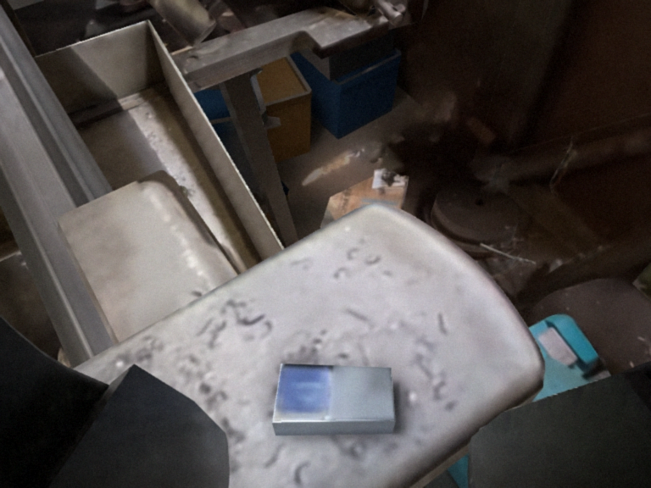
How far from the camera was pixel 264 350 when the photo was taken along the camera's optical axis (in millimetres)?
157

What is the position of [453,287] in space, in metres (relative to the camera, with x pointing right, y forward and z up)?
(0.039, 0.168, -0.013)

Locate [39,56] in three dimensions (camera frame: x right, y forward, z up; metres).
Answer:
(-0.264, 0.513, 0.173)

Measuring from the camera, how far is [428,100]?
75.22 inches

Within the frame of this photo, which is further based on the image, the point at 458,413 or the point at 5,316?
the point at 5,316

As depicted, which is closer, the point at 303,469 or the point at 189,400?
the point at 189,400

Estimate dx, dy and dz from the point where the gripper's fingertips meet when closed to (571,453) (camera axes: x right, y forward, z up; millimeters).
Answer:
(23, -42, 10)

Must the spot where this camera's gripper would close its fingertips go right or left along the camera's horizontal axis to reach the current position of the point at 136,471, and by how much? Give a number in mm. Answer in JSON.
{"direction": "left", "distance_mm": 23}

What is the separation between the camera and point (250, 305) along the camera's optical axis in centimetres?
16.6

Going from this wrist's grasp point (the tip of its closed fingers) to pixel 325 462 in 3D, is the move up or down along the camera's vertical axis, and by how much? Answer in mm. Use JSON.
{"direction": "down", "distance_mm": 22}

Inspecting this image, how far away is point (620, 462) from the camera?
0.165ft

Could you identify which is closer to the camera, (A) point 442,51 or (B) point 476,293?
(B) point 476,293

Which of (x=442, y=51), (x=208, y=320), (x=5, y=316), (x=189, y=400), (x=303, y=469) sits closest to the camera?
(x=189, y=400)

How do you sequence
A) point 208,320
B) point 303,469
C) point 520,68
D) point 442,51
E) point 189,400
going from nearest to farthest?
point 189,400
point 303,469
point 208,320
point 520,68
point 442,51

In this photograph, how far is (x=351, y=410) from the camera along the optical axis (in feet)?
0.445

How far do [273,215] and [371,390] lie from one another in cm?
122.2

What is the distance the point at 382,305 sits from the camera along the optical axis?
6.50 inches

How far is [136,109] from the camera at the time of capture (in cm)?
58.2

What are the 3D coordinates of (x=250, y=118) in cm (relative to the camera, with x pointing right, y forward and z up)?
(-12.9, 95.3, 21.6)

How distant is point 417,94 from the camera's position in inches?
76.70

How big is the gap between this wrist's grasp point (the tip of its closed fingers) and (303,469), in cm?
4.5

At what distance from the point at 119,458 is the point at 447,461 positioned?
0.112m

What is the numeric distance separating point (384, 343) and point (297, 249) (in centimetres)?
4.2

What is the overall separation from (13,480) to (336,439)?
111mm

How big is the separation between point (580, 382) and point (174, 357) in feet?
3.281

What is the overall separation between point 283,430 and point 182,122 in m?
0.482

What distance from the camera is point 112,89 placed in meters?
0.573
